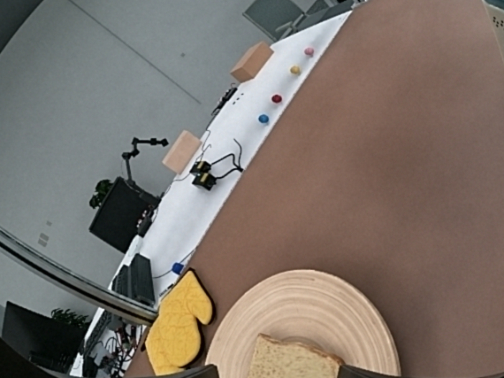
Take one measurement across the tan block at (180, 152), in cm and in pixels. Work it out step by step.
True size ≈ 17.7 cm
Opposite edges: (170, 169), (193, 135)
Size in the image = √((193 − 170)² + (169 − 135)²) = 41 px
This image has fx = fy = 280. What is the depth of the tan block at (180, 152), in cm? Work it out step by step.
Depth = focal length × true size ÷ size in the image = 280 × 17.7 ÷ 41 = 120.9 cm
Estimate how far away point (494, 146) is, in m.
0.28
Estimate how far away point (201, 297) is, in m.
0.51
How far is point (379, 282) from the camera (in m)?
0.30
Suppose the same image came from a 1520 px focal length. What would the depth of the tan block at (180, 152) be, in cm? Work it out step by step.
Depth = focal length × true size ÷ size in the image = 1520 × 17.7 ÷ 41 = 656.2 cm
